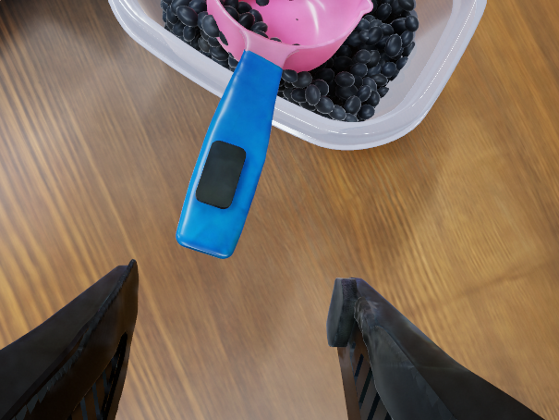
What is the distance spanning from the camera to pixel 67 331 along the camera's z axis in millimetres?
63

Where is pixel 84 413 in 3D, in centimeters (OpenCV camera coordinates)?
(-3.4, 3.5, 7.2)

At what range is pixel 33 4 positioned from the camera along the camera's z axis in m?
0.239

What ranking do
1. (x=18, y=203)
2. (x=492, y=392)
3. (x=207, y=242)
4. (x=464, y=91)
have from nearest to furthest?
(x=492, y=392) < (x=207, y=242) < (x=18, y=203) < (x=464, y=91)

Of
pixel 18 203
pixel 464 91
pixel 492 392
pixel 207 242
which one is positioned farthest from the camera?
pixel 464 91

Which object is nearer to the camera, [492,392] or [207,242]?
[492,392]

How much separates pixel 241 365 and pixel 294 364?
0.030 m

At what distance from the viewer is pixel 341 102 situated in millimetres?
231

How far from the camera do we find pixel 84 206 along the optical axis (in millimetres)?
240

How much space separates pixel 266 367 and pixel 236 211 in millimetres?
128

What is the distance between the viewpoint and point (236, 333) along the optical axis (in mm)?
248

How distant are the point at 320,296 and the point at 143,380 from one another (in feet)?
0.366

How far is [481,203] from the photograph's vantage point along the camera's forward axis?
0.267 m

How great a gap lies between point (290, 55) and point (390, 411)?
153 millimetres

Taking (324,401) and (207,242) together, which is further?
(324,401)

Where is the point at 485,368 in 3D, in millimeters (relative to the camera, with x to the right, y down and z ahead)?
(115, 89, 264)

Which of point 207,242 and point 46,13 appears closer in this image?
point 207,242

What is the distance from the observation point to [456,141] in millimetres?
266

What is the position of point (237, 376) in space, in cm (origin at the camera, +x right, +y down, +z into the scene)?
(-2.5, 9.5, 24.7)

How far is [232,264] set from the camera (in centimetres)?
24.9

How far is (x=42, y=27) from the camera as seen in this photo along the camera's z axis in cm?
23.9

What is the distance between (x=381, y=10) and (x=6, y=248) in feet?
0.813

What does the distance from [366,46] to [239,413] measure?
213 millimetres
